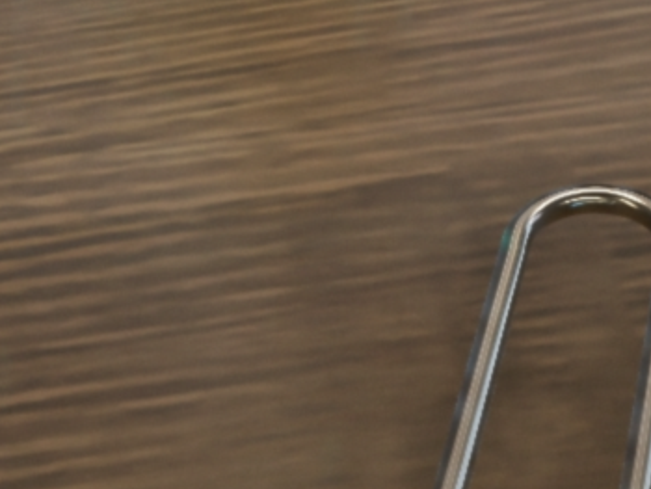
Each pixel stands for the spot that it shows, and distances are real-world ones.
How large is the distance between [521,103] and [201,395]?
81 millimetres

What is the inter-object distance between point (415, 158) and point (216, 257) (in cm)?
3.7

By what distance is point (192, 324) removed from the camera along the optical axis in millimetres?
231

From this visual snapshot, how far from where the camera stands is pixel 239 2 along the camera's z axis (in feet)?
0.991

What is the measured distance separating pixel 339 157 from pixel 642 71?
5.4 centimetres

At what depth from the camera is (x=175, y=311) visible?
0.234 metres

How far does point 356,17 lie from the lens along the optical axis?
11.57 inches

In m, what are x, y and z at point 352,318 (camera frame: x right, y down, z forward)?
(0.004, 0.011, 0.229)

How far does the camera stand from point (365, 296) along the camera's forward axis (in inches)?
9.15

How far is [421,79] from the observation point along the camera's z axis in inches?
10.86

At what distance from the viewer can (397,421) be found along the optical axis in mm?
212

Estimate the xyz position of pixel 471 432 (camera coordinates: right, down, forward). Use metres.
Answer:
(0.016, 0.021, 0.177)

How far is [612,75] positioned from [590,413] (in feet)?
0.265

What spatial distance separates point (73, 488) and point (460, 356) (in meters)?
0.055

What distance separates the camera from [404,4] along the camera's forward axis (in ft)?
0.971

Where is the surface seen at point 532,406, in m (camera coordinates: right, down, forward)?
(0.027, 0.021, 0.212)

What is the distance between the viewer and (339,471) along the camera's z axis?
0.675ft

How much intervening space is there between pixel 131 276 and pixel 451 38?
79 millimetres
